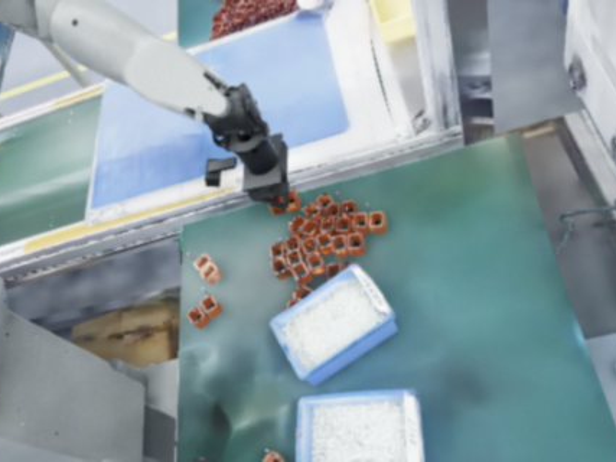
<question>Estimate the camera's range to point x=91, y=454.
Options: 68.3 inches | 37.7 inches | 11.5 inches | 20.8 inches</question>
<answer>37.7 inches</answer>
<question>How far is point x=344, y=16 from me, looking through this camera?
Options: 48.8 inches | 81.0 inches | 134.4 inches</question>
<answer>48.8 inches</answer>
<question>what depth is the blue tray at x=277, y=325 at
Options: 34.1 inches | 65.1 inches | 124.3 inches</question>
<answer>34.1 inches</answer>
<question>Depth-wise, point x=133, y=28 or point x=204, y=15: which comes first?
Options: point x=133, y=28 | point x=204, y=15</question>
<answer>point x=133, y=28</answer>
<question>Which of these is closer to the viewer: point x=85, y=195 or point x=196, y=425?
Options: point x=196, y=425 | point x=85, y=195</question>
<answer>point x=196, y=425</answer>
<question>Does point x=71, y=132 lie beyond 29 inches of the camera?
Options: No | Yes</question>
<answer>Yes</answer>
